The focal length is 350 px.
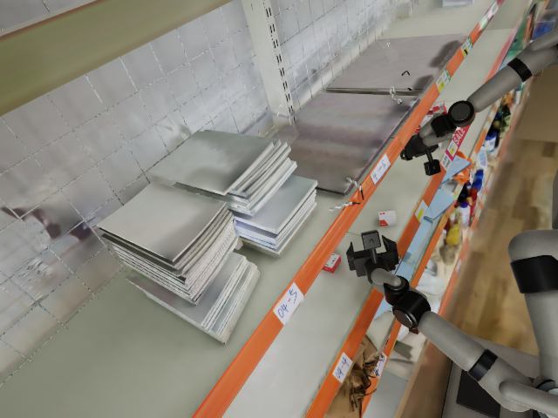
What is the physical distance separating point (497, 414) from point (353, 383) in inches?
28.46

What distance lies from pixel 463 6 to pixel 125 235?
5.013 feet

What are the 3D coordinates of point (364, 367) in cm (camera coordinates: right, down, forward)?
(27.1, 50.4, 110.2)

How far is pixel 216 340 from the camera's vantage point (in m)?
0.51

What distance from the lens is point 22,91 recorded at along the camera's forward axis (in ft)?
0.68

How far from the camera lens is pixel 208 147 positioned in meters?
0.65

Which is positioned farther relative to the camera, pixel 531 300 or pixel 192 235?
pixel 531 300

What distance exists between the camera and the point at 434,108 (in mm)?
1419

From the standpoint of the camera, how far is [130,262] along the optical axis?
0.57 metres

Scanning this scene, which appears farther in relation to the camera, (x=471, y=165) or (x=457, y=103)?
(x=471, y=165)

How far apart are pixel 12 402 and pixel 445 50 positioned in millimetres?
1304

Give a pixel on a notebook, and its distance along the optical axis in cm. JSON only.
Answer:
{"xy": [202, 154], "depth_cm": 63.7}

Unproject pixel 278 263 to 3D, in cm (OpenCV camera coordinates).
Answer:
(-0.1, 9.4, 59.4)

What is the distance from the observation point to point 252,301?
1.797 ft

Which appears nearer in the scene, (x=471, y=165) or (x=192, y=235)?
(x=192, y=235)

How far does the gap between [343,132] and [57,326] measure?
0.71m

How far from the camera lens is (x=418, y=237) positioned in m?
1.42

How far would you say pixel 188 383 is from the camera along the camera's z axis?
47.2 cm
